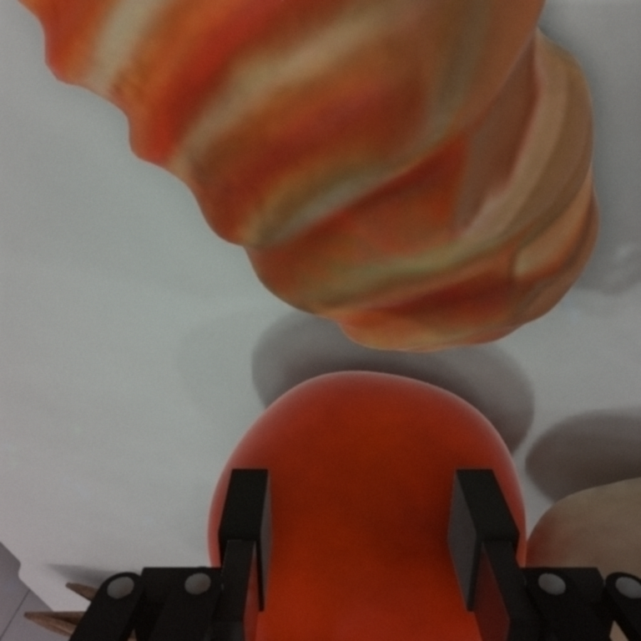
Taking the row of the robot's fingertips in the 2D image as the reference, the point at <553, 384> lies above it.
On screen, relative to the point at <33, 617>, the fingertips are higher.
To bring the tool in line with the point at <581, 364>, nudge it right.
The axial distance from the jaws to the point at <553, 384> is 3.8 centimetres.
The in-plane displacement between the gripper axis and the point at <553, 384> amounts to 4.9 centimetres to the right and 0.5 centimetres up.
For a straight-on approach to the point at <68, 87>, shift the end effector 5.9 centimetres to the left and 7.2 centimetres up.
